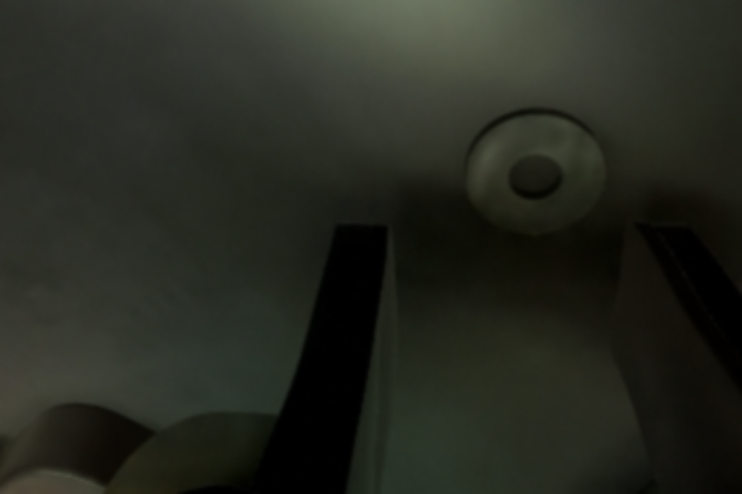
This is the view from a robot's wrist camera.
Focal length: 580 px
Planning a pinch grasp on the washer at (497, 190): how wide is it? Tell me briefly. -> Side to side, the width of the washer at (497, 190) is about 0.019 m.
